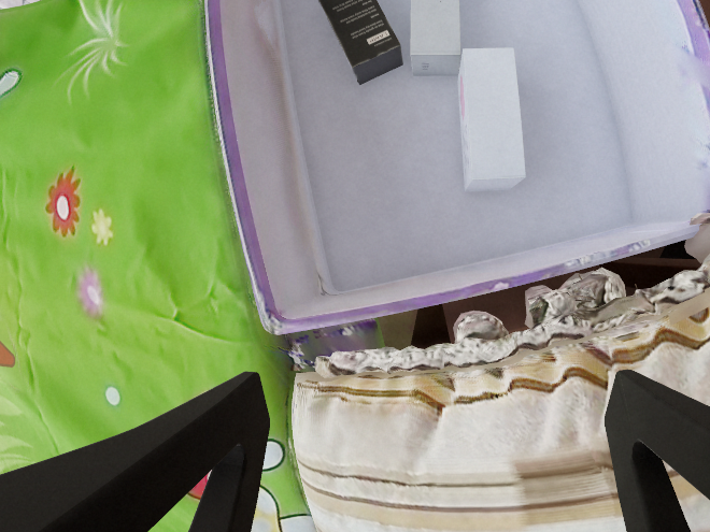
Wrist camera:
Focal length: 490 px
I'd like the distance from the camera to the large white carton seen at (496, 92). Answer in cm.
Estimated at 27.6 centimetres.

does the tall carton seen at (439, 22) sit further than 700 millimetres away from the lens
Nope.

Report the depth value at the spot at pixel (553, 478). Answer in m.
Somewhere near 0.140 metres.

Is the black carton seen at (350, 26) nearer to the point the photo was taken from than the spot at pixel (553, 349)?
Nope.

